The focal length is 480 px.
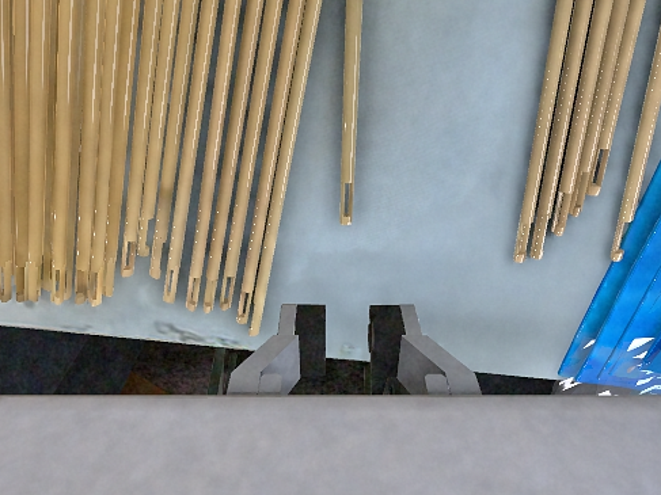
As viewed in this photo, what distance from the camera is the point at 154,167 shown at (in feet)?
0.688

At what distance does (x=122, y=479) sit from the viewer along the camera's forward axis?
94 millimetres

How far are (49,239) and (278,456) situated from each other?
0.186m

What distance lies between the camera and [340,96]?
0.201 meters

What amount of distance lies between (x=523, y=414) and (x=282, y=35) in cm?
15.7

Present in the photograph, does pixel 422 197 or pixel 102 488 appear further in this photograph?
pixel 422 197

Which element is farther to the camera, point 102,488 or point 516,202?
point 516,202

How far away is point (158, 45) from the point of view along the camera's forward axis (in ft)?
0.624

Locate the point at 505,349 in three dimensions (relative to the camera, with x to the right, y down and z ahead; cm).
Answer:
(9.9, 5.8, 27.3)

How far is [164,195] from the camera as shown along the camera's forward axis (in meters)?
0.216

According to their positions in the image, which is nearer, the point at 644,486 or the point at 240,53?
the point at 644,486

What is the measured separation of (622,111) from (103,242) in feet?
0.773

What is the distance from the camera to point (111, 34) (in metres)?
0.177

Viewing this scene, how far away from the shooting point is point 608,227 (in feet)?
0.763

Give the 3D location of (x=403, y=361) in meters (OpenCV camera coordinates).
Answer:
(0.022, 0.035, 0.146)

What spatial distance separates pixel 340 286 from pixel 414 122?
91 millimetres

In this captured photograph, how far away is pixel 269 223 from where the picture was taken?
22.4cm
